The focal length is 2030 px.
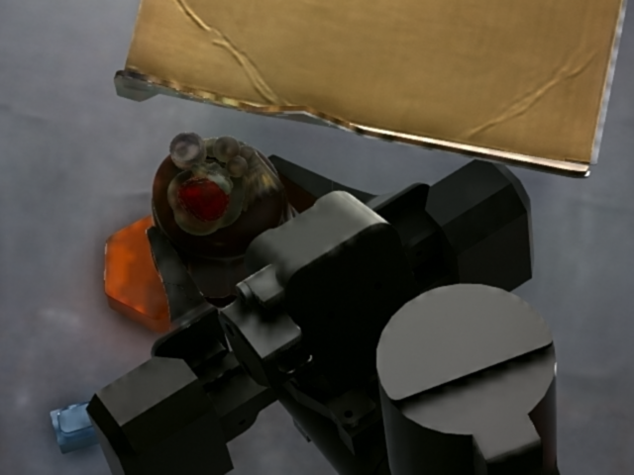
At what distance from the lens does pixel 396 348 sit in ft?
2.13

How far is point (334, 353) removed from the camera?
71.5 centimetres

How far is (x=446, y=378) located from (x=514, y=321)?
0.03m

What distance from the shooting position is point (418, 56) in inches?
29.75

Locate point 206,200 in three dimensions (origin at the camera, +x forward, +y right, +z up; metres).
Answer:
(0.782, -0.043, 0.014)

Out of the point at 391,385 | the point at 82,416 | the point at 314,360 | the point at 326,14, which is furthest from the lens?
the point at 82,416

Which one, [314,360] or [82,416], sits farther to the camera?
[82,416]

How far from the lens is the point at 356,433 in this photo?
2.353ft

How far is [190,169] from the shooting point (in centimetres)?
80.0

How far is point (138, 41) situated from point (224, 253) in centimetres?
9.2

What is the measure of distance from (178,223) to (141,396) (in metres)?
0.09

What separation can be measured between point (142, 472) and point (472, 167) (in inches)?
6.75

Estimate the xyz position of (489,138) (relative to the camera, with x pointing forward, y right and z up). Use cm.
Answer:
(74.8, 6.4, 3.7)

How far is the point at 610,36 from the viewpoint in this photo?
0.75m

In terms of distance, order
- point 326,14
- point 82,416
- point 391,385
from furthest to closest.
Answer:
point 82,416 → point 326,14 → point 391,385

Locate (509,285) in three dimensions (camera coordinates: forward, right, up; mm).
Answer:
(803, 76, -19)

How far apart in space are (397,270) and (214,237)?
10.8 centimetres

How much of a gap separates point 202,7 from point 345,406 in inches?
6.40

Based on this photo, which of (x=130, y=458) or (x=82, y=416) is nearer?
(x=130, y=458)

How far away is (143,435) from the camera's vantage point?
732mm

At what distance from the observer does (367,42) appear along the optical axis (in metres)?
0.76

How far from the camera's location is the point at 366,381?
28.60 inches
